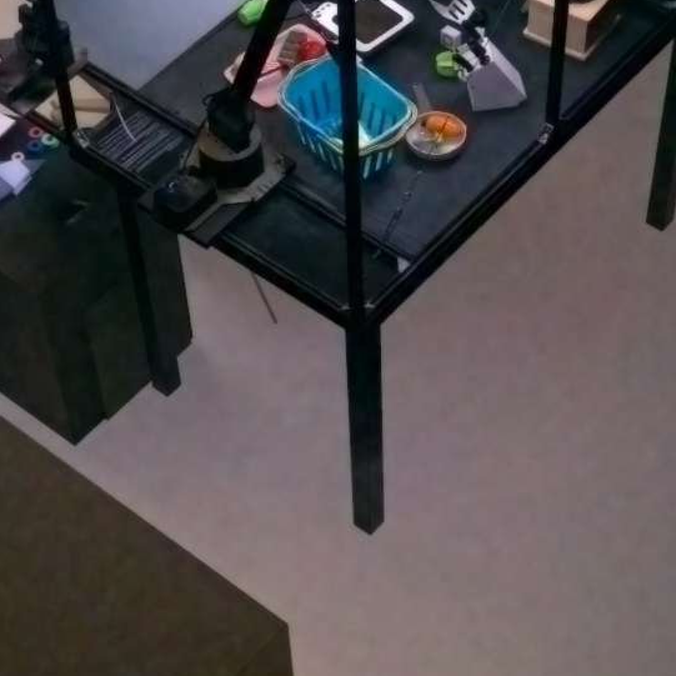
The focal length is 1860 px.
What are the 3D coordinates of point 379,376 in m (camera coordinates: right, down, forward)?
(0.081, 0.076, 3.688)

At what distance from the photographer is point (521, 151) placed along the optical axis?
374.6 centimetres

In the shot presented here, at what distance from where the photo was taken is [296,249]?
3.61 meters

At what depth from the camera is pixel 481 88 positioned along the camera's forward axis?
148.15 inches

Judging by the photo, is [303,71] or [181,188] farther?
[303,71]

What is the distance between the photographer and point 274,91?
387.3cm

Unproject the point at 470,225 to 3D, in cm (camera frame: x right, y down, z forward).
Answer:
(25.4, -21.6, 363.3)

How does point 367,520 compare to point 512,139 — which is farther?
point 367,520

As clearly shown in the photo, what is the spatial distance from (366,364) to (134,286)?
27.63 inches

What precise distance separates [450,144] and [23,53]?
913 millimetres

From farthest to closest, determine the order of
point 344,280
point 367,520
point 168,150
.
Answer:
1. point 367,520
2. point 168,150
3. point 344,280

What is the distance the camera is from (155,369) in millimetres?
4284

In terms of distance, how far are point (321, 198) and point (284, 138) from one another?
0.18 metres

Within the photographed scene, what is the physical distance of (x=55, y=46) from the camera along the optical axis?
11.729 feet

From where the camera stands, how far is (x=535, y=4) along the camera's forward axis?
3876 millimetres

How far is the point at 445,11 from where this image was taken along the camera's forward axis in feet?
12.54

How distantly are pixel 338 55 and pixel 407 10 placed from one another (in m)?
1.09

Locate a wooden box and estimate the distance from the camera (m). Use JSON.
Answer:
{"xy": [580, 21], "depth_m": 3.835}
